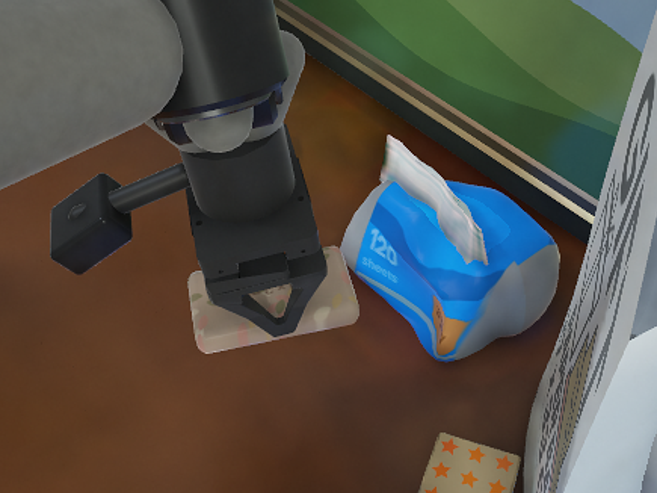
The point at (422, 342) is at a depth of 25 in.
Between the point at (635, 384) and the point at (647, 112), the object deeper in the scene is the point at (647, 112).
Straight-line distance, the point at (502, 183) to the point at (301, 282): 14 in.
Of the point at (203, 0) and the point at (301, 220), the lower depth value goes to the point at (203, 0).
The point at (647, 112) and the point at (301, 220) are 7 in apart.
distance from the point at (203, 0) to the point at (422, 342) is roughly 16 in
